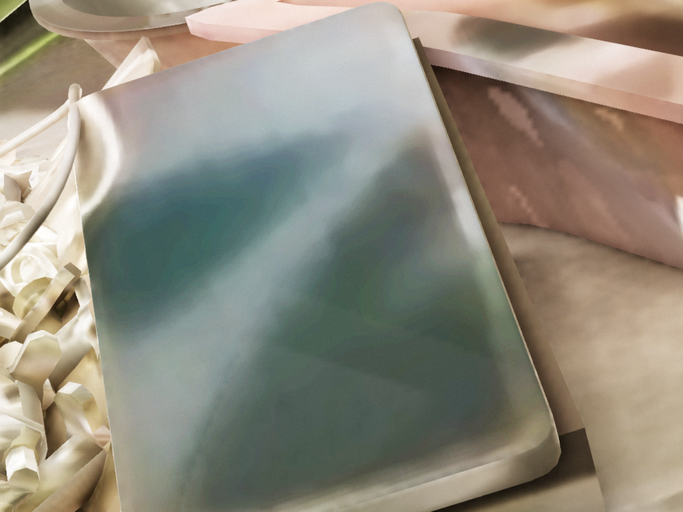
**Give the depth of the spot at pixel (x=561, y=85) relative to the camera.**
42.1 cm

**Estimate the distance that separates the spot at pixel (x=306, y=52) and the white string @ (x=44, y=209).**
7.6 cm

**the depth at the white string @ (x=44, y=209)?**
42.2 cm

